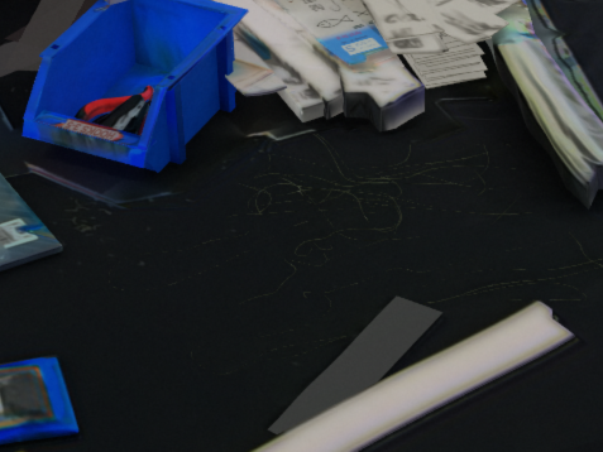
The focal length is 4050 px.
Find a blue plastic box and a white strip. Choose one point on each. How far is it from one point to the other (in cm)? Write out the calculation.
Blue plastic box: at (85, 63), depth ≈ 344.7 cm
White strip: at (381, 408), depth ≈ 309.3 cm
Difference in the image plane ≈ 34.8 cm
Depth difference = 344.7 - 309.3 = 35.4 cm
Straight-line distance = √(difference in the image plane² + depth difference²) = √(34.8² + 35.4²) = 49.6 cm
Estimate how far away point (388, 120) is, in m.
3.42
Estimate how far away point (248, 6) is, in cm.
355.7
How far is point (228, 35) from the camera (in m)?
3.43
